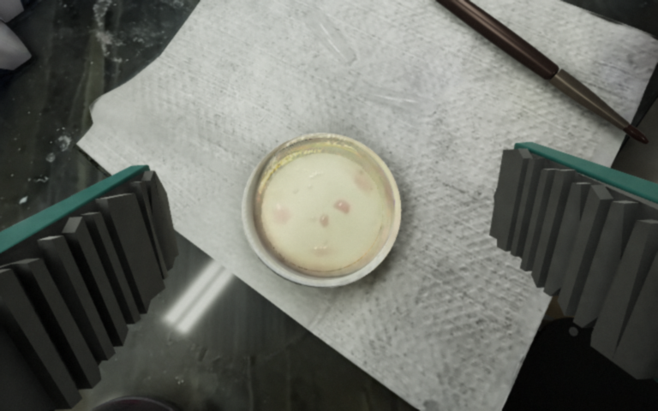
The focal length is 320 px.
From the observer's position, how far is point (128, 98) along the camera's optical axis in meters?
0.15

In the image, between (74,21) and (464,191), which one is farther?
(74,21)

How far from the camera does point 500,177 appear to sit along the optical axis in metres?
0.08

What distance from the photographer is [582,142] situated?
146mm

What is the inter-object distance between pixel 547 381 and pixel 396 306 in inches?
18.23

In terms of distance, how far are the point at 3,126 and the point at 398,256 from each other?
20.0 cm

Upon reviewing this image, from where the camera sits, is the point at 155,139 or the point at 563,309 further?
the point at 155,139

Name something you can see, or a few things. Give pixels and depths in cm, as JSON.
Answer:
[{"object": "shallow round dish", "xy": [326, 239], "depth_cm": 13.2}, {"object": "brown handled brush", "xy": [521, 50], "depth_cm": 15.0}]

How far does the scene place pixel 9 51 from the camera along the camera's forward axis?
0.516ft

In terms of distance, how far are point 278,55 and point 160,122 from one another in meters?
0.07

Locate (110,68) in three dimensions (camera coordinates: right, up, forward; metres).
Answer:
(-0.111, 0.070, 0.165)

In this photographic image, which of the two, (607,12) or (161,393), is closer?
(161,393)

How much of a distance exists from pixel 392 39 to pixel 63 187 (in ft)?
0.57

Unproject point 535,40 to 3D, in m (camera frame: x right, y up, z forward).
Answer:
(0.102, 0.081, 0.160)

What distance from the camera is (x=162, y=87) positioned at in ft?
0.52

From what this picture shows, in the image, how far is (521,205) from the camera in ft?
0.23

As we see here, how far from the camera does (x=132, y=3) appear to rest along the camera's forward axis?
17.5cm

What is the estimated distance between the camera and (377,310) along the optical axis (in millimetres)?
131
